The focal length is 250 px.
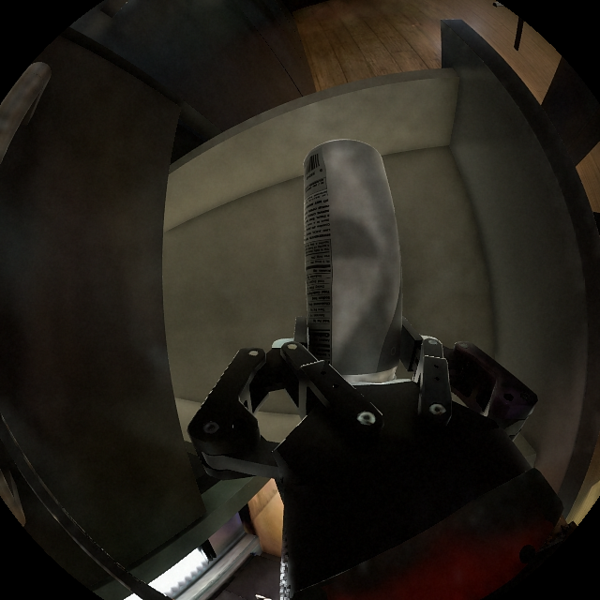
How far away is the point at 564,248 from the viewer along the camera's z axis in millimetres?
61

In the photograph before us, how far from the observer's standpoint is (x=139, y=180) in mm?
117

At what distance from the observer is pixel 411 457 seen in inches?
1.44

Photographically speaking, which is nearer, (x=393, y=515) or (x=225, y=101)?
(x=393, y=515)

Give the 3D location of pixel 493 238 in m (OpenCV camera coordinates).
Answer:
(0.145, -0.046, 0.142)

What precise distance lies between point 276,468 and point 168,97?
0.25m

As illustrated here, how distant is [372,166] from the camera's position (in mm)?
130

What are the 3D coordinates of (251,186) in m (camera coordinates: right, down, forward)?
(-0.052, -0.123, 0.244)

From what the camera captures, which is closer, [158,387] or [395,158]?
[158,387]

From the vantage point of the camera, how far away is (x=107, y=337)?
0.10 m

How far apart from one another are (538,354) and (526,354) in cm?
1.7

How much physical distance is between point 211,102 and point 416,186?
0.21 m

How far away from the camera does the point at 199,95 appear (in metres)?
0.16

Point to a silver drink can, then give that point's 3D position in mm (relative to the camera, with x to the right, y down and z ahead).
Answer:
(352, 344), at (28, 24, 128)

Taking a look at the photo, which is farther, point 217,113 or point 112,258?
point 217,113

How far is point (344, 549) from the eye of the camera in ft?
0.09

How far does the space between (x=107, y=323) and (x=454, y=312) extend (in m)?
0.24

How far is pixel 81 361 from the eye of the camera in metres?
0.08
